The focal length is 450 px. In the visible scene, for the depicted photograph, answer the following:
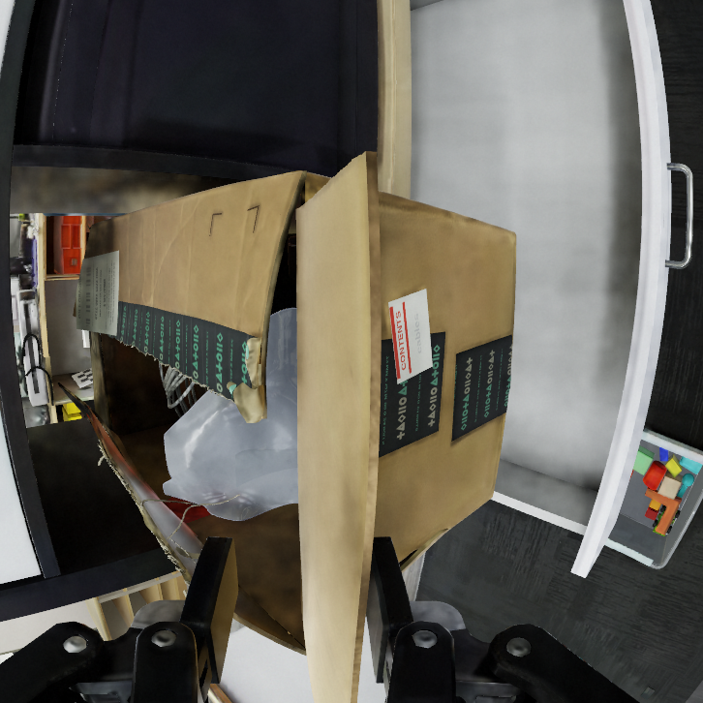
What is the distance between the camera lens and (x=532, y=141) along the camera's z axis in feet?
1.635

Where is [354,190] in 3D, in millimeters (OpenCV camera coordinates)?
(1, -34, 92)

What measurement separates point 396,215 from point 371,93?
312 millimetres

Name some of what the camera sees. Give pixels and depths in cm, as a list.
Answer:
- brown cardboard box (423, 301): 26.1 cm

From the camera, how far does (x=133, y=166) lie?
295mm

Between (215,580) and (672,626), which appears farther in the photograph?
(672,626)

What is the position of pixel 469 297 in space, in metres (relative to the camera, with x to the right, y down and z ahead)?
(0.081, -0.036, 0.301)

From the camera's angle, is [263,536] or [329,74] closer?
[263,536]

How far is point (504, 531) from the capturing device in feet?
4.453

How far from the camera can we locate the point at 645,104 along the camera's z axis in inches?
12.10

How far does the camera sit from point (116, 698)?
65mm

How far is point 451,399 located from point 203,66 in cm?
35.1

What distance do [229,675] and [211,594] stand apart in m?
1.749

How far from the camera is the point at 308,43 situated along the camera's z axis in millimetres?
407

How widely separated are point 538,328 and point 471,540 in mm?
1161

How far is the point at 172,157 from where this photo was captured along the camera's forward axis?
0.317 meters

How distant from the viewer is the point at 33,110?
0.241 m

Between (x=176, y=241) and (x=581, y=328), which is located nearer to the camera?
(x=176, y=241)
